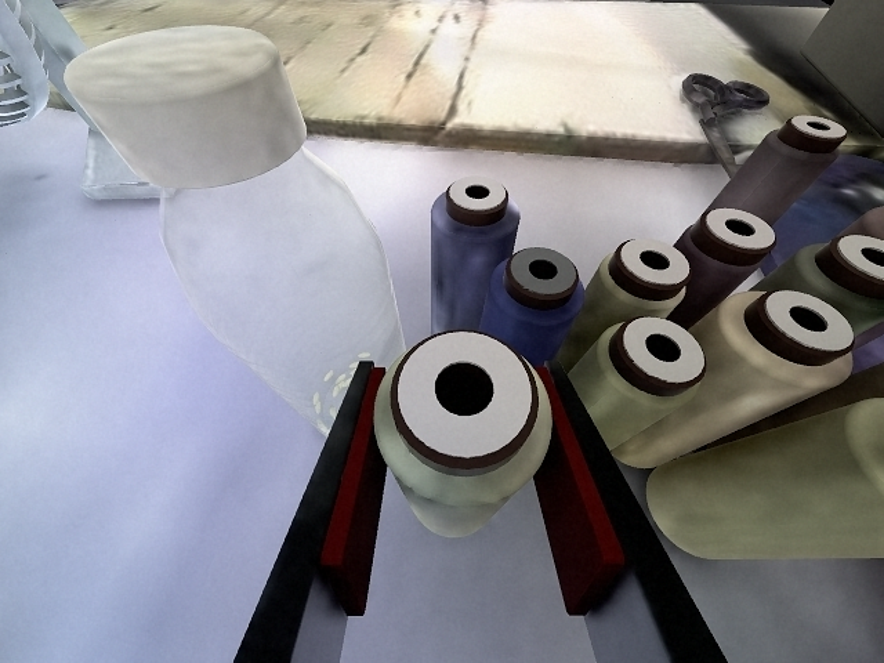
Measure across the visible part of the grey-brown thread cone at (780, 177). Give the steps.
Real size ~ 3.6 cm
Edges: (752, 151), (800, 195)
Size in pixels = sqrt((800 - 752)**2 + (195 - 151)**2) = 65 px
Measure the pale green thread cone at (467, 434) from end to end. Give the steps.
Real size ~ 3.4 cm
Edges: (395, 360), (519, 488)
Size in pixels = sqrt((519 - 395)**2 + (488 - 360)**2) = 178 px
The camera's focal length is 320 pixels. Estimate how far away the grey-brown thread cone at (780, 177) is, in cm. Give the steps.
Depth = focal length * real size / size in pixels = 320 * 3.6 / 65 = 17.7 cm
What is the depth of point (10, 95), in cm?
21.6
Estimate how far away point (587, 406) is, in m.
0.12
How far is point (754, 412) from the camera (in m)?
0.12
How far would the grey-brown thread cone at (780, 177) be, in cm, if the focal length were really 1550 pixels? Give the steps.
Depth = focal length * real size / size in pixels = 1550 * 3.6 / 65 = 85.8 cm
